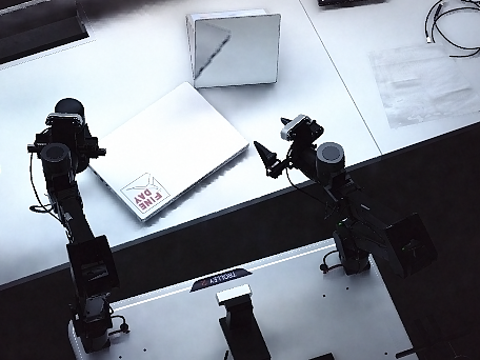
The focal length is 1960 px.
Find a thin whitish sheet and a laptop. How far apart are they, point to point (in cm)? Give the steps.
Thin whitish sheet: at (422, 95), depth ≈ 462.1 cm
Laptop: at (153, 141), depth ≈ 450.2 cm
Difference in the image plane ≈ 64.1 cm
Depth difference = 462.1 - 450.2 = 11.9 cm
Total distance = √(difference in the image plane² + depth difference²) = √(64.1² + 11.9²) = 65.2 cm
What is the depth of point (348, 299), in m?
4.326
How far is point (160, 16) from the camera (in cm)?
471.9
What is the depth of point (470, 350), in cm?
510.5
